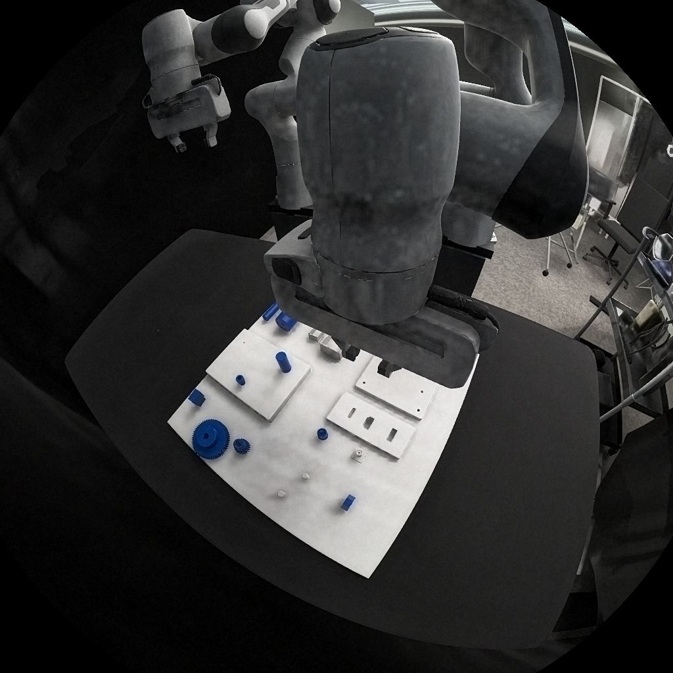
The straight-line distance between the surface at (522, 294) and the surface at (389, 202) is 1.994 m.
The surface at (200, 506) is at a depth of 0.300 m.
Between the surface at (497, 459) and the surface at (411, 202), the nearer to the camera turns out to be the surface at (411, 202).
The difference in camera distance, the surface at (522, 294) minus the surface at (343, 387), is 1.194 m.
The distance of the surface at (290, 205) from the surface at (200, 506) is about 0.764 m.
